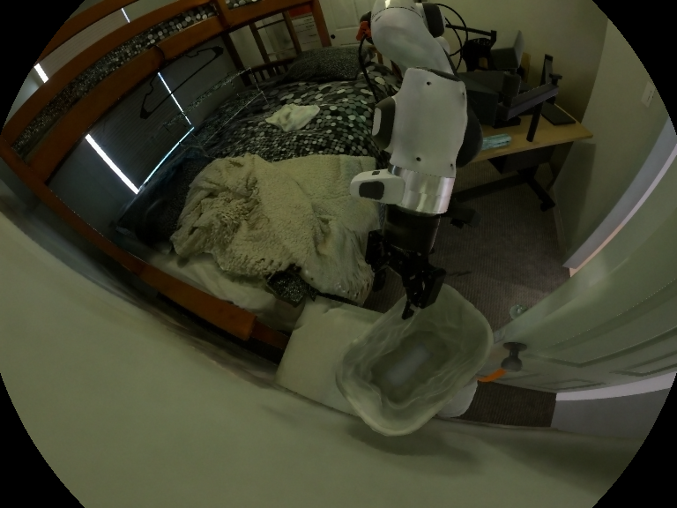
Determine the distance from the point at column 168, row 190 to the white cloth seen at column 292, row 119.
A: 13 inches
B: 28 inches
Answer: B
Need the closer of the black clothes hanger seen at column 144, row 115 and the dark speckled pillow seen at column 315, row 64 to the camera.
A: the dark speckled pillow
B: the black clothes hanger
Answer: B
From where this photo was taken, how far away is the white bin seen at column 401, row 398?
A: 38 inches
B: 20 inches
C: 11 inches
Answer: B
Now find how far the white bin seen at column 401, row 398 is from the cream blanket seen at column 258, row 235.
A: 12 inches
B: 48 inches
C: 25 inches
Answer: C
What's the straight distance from the point at column 237, row 214 over to the dark speckled pillow seen at column 315, row 64?
A: 55 inches
B: 27 inches
C: 230 inches
D: 112 inches
Answer: A
In this image, is the white cloth seen at column 292, row 119 over 30 inches away from the camera?
A: Yes
B: No
Answer: A
Estimate the distance from the camera to the cream blanket seen at column 258, row 235.
A: 17 inches
B: 52 inches
C: 10 inches
D: 30 inches
Answer: D
Of the two, the point at column 237, row 214 and the point at column 348, row 124, which one is farther back?
A: the point at column 348, row 124
B: the point at column 237, row 214
Answer: A
